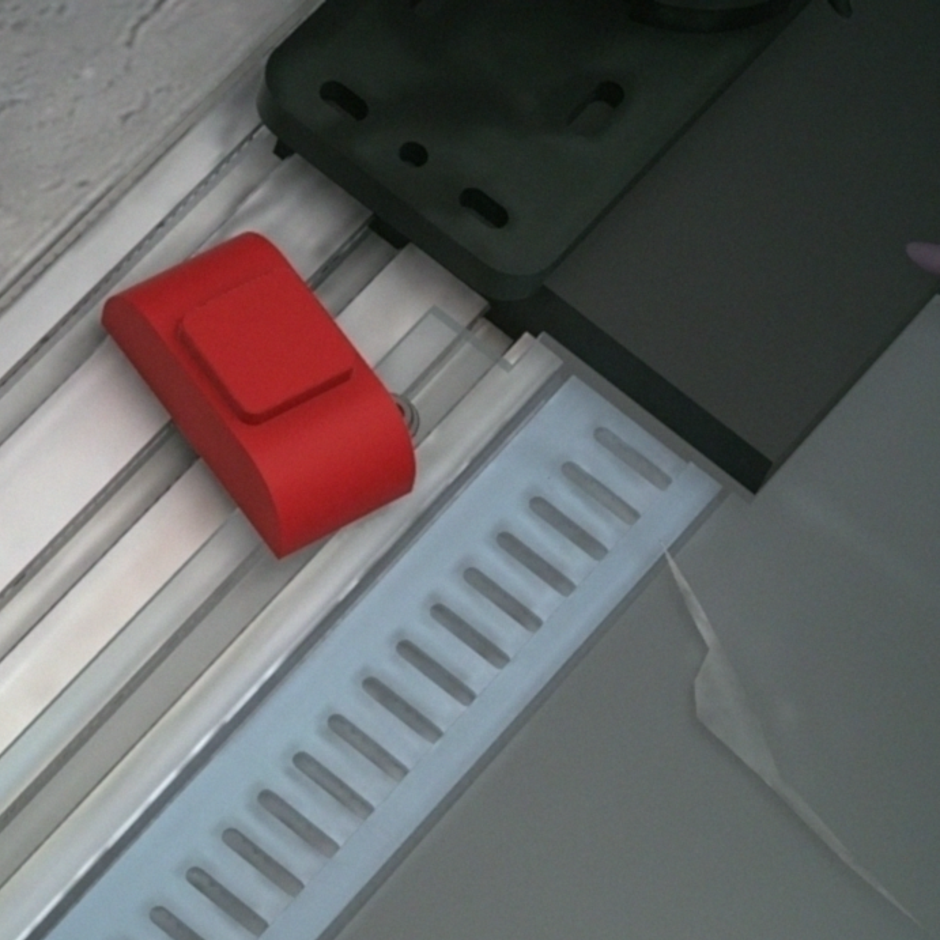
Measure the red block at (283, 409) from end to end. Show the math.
Actual span ≈ 6.2 cm
Opposite edges: (176, 265), (363, 516)
Span in the image = √((363 − 176)² + (516 − 265)²) = 313 px
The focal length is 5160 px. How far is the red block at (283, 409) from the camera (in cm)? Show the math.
Depth = focal length × actual span ÷ span in the image = 5160 × 6.2 ÷ 313 = 102.2 cm
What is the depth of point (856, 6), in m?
1.068
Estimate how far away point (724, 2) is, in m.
1.042
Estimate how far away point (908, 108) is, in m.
1.058
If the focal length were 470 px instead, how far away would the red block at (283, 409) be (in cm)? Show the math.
Depth = focal length × actual span ÷ span in the image = 470 × 6.2 ÷ 313 = 9.3 cm
